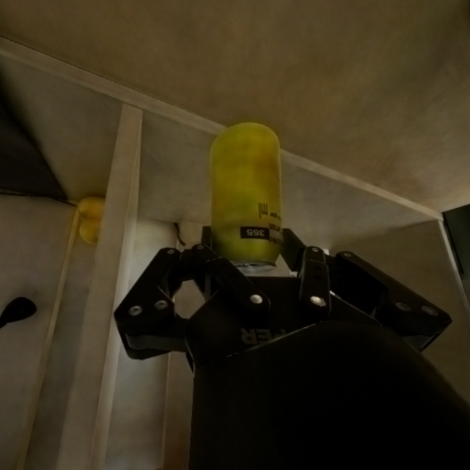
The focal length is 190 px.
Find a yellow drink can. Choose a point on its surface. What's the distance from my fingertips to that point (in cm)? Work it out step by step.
Where the fingertips would meet: pixel (245, 233), depth ≈ 17.2 cm
Yellow drink can: pixel (243, 199), depth ≈ 14.1 cm
Forward = object depth − fingertip depth = 14.1 − 17.2 = -3.1 cm
Right of the fingertips ≈ -0.6 cm
Down from the fingertips ≈ -2.3 cm
Total distance = √(forward² + right² + down²) = √((-3.1)² + (-0.6)² + (-2.3)²) = 3.9 cm
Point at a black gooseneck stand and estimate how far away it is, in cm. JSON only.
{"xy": [13, 313], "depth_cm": 24.0}
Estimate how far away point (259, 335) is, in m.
0.069
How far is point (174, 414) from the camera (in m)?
0.329
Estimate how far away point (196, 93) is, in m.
0.182
